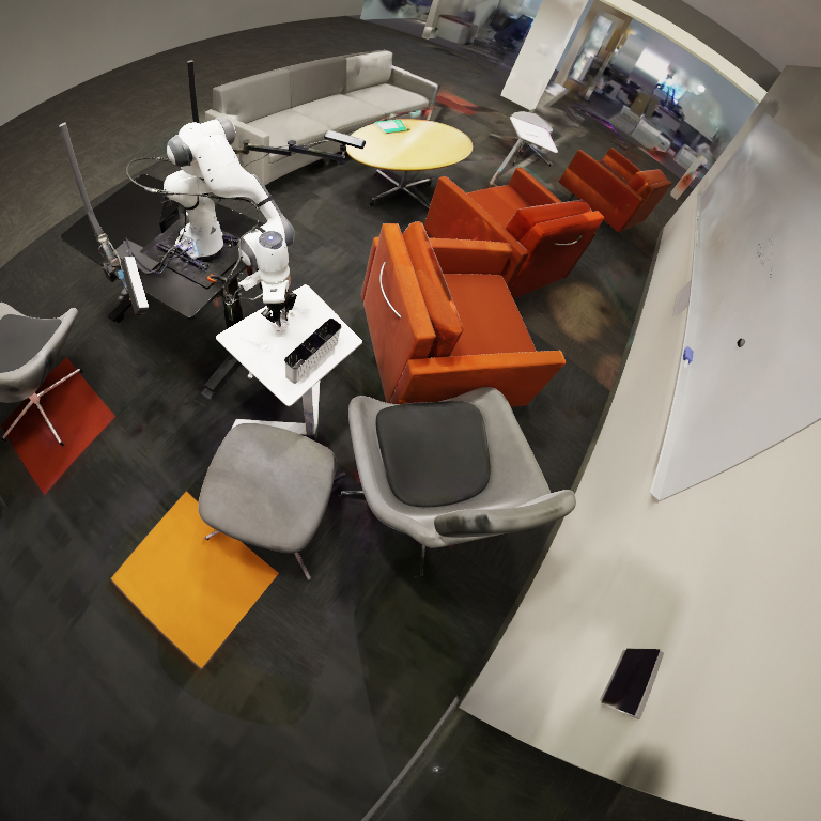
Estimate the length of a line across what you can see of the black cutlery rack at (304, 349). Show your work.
Physical span ~ 27.9 cm
Opposite edges: (285, 374), (339, 323)
Span in the image = sqrt((339 - 285)**2 + (374 - 323)**2) = 74 px
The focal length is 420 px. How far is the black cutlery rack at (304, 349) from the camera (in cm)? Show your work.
Distance from the camera = focal length * physical span / span in the image = 420 * 27.9 / 74 = 158.4 cm
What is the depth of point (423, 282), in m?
1.73
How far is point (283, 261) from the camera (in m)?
1.08
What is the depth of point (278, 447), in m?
1.64
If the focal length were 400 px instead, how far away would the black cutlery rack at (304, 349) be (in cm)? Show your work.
Distance from the camera = focal length * physical span / span in the image = 400 * 27.9 / 74 = 150.8 cm
